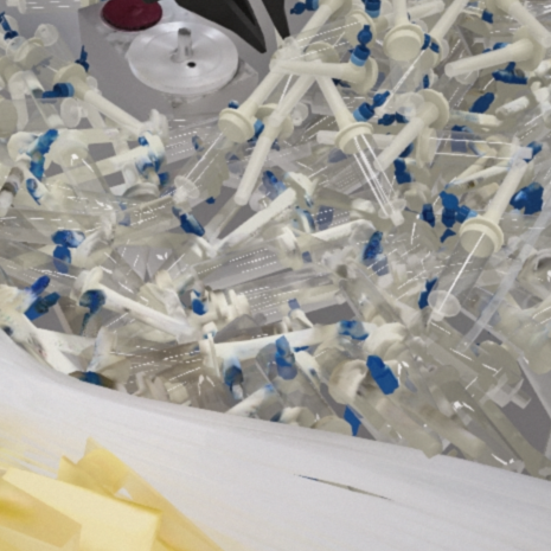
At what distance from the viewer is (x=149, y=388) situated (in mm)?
317

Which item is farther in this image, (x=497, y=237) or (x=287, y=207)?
(x=287, y=207)

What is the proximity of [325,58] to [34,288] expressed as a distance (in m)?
0.18

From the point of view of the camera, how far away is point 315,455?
0.931 feet

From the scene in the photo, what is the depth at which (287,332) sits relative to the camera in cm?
35.1

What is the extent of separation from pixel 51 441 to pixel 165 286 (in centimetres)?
9.7

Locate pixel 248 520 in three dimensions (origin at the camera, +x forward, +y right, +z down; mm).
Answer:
(270, -8, 76)

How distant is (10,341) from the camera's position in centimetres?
30.9

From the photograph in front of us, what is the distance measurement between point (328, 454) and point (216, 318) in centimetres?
9.2

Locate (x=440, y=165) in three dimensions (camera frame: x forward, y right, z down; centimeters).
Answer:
(43.0, 8.0, -5.4)

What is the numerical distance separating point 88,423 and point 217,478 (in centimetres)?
4.6

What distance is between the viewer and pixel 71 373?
1.028 ft

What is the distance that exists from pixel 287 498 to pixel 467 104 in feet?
0.82

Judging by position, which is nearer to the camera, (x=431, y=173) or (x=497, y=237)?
(x=497, y=237)

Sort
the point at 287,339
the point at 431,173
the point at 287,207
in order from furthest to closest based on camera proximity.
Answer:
1. the point at 431,173
2. the point at 287,207
3. the point at 287,339

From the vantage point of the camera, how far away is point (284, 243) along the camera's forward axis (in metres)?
0.38

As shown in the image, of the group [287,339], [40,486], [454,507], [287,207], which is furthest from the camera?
[287,207]

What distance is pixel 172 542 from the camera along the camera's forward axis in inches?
10.11

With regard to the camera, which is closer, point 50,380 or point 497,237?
point 50,380

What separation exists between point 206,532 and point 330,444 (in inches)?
2.01

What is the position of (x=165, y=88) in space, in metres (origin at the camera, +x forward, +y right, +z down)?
(0.418, -0.052, -0.089)

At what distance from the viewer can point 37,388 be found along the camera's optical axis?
29.4 centimetres

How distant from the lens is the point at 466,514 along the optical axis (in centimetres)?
27.3
